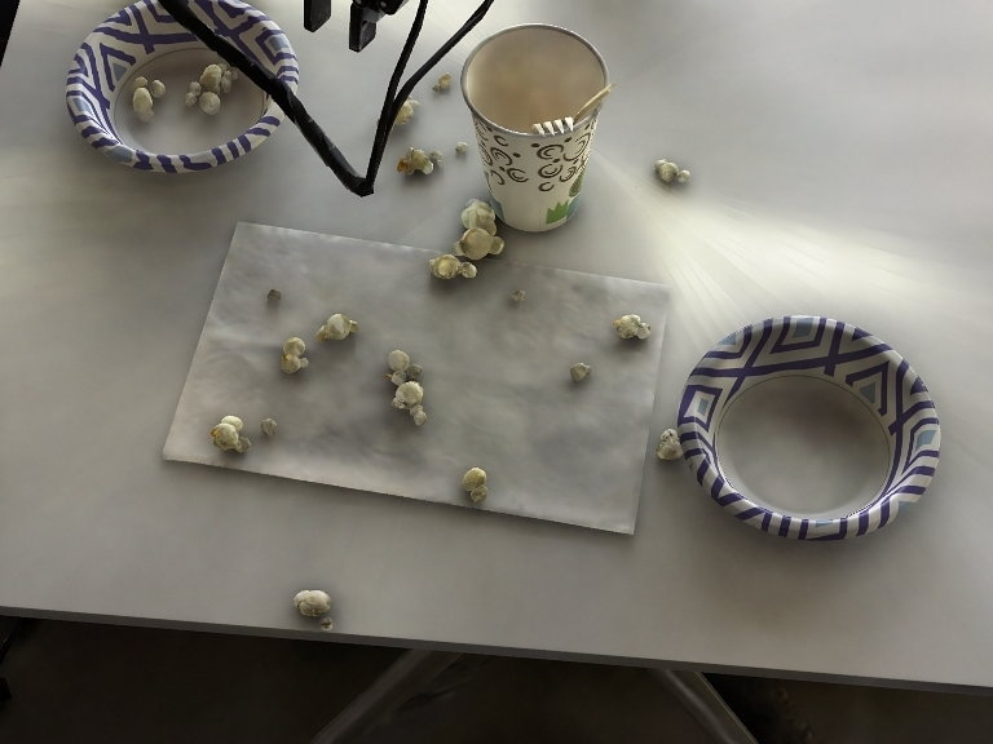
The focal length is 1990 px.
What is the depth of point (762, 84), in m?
1.329
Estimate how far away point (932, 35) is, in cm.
135.0
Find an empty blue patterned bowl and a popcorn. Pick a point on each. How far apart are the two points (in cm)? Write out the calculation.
Empty blue patterned bowl: at (815, 451), depth ≈ 117.7 cm
Popcorn: at (472, 248), depth ≈ 124.0 cm
Gap across the image ≈ 23.8 cm
Depth gap = 124.0 − 117.7 = 6.3 cm
Total distance = √(gap across the image² + depth gap²) = √(23.8² + 6.3²) = 24.6 cm
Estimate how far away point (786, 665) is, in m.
1.105
